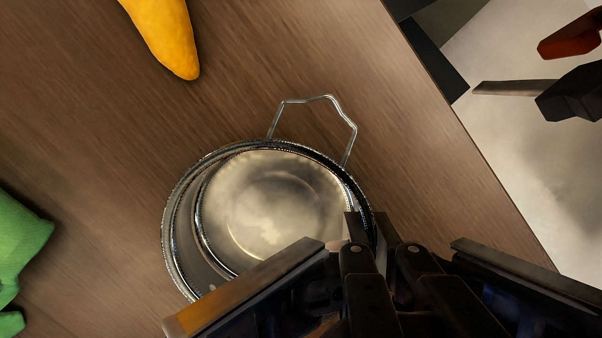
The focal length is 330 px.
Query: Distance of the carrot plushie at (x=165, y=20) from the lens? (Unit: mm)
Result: 157 millimetres.
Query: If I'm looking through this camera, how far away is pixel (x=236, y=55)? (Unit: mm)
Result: 183 millimetres.
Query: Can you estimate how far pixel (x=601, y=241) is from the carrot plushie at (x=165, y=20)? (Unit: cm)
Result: 132.5 centimetres.
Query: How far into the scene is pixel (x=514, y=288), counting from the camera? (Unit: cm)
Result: 10.3 centimetres.
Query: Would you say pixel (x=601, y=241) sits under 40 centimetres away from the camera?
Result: No.
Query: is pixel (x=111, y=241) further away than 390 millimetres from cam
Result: No.
